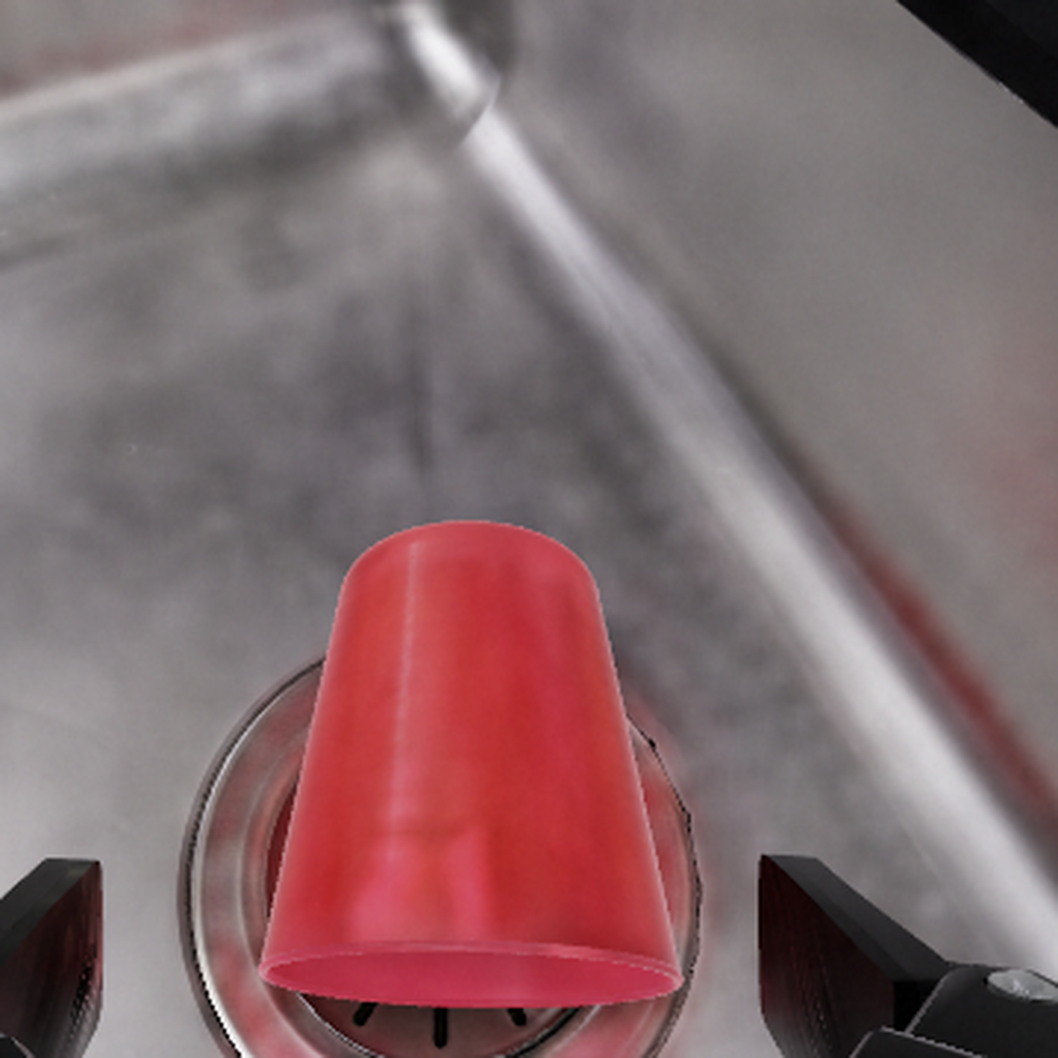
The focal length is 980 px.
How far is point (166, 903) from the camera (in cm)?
22.0
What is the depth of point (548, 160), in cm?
31.5
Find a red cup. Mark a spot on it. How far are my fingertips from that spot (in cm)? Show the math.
Where the fingertips would meet: pixel (434, 900), depth ≈ 14.1 cm
Red cup: pixel (506, 792), depth ≈ 16.5 cm
Ahead = object depth - fingertip depth = 16.5 - 14.1 = 2.4 cm
Right of the fingertips ≈ 1.3 cm
Down from the fingertips ≈ -0.9 cm
Straight-line distance = √(ahead² + right² + down²) = √(2.4² + 1.3² + (-0.9)²) = 2.9 cm
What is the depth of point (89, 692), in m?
0.244
